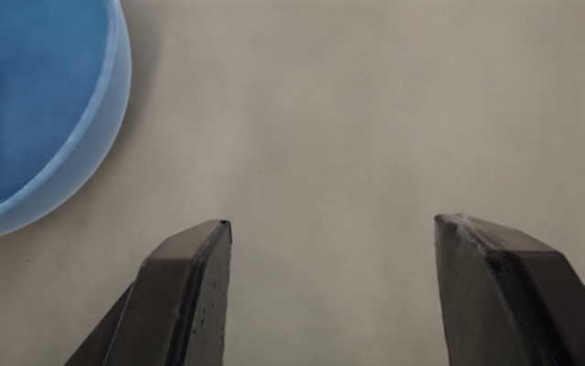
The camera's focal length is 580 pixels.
the spot at (58, 250) vertical displacement from end effector boresight, wrist camera	down by 75 mm
lateral gap from the gripper to the spot at (154, 22)	left by 67 mm
end effector to the spot at (493, 7) axial	149 mm
pre-approach end effector alignment for the spot at (493, 7)	right by 74 mm, up by 10 mm
the spot at (58, 250) sideways distance from gripper	left by 100 mm
